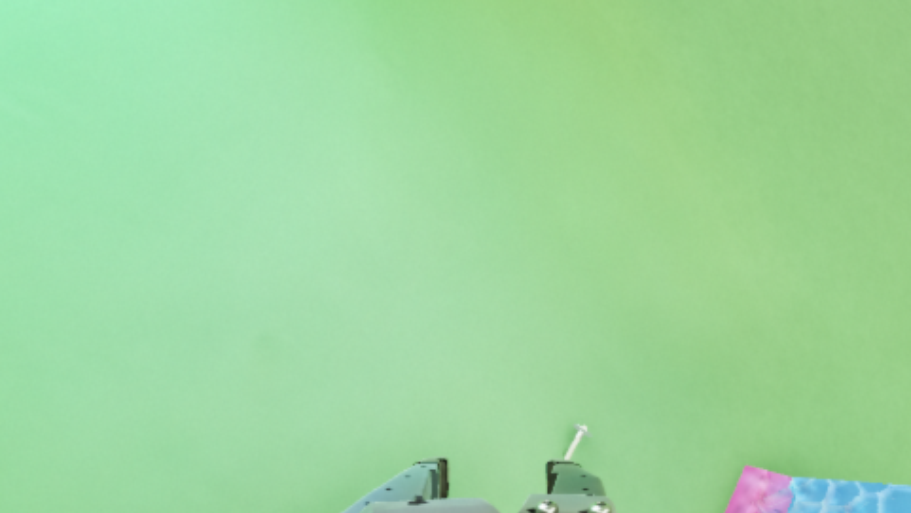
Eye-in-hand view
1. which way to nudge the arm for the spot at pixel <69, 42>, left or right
From what I can see, left.
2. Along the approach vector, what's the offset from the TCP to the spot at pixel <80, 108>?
Roughly 5.4 centimeters.
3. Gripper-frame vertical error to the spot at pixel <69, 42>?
Move 13.3 centimeters up.
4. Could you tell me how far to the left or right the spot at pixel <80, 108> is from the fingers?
Best guess: 14.6 centimeters left.
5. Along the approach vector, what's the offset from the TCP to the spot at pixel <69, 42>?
Roughly 6.2 centimeters ahead of the tips.
